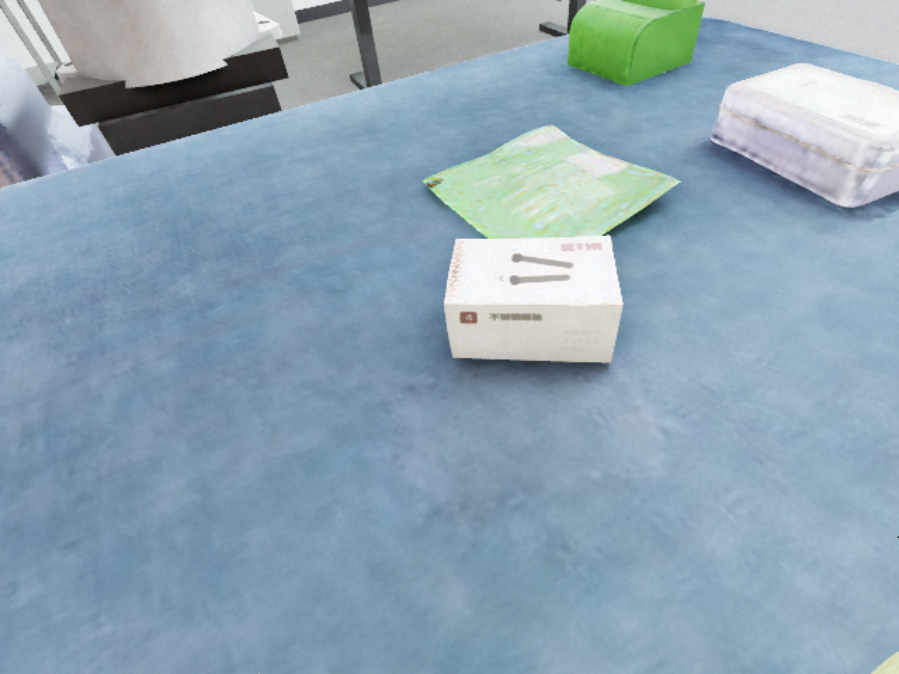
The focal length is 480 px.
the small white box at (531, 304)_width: 6 cm
